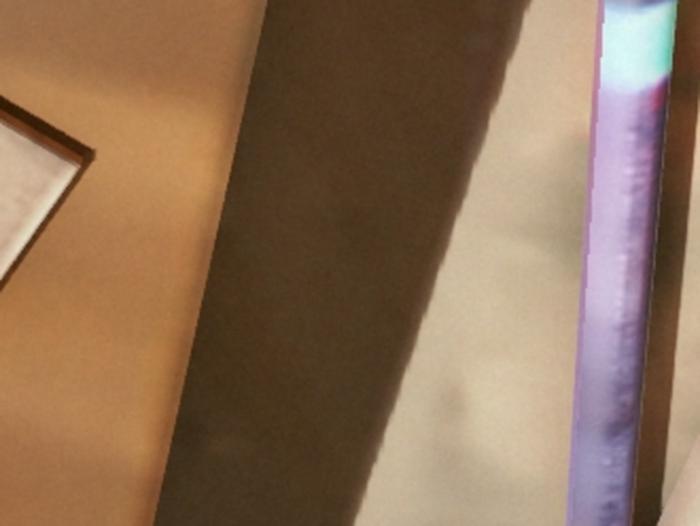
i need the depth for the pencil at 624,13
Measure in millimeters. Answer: 171 mm
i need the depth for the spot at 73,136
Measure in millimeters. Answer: 137 mm
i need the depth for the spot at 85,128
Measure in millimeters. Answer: 137 mm
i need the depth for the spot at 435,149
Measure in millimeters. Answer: 187 mm
